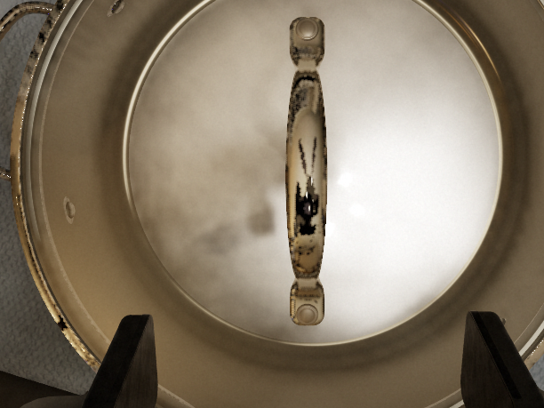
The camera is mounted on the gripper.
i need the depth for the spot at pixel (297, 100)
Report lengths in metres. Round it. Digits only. 0.25
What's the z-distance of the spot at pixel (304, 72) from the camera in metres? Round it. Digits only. 0.26
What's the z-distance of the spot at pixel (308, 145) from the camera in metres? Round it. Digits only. 0.24
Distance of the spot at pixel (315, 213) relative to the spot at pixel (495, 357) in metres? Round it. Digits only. 0.12
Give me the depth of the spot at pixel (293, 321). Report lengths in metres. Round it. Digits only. 0.29
